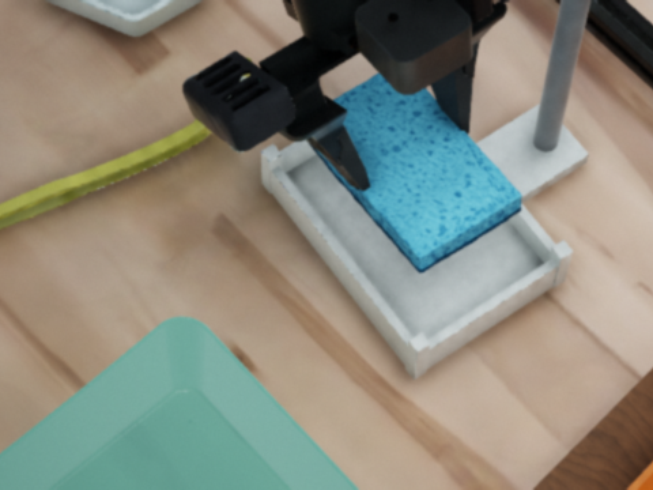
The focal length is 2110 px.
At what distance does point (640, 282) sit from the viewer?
110.3 cm

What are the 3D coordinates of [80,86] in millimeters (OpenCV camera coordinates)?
(-134, -86, 1151)

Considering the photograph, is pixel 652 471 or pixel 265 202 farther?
pixel 265 202

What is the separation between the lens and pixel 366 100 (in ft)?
3.51

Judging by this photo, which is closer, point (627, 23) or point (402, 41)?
point (402, 41)

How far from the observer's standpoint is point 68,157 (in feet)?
3.71

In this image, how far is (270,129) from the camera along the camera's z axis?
3.188 feet

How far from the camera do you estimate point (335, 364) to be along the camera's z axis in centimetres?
108.1

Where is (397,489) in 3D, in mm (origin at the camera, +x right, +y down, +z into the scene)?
(36, 122, 1051)

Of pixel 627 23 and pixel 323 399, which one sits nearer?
pixel 323 399

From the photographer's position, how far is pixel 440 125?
106.1 cm

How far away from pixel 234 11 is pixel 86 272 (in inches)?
6.98

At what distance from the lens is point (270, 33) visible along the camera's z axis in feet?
3.83

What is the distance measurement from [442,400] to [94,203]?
214mm

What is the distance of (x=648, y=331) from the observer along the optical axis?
3.579 feet

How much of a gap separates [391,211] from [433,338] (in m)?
0.07

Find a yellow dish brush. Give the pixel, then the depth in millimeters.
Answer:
[98, 174], 1105 millimeters

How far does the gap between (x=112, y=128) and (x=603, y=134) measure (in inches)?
10.46
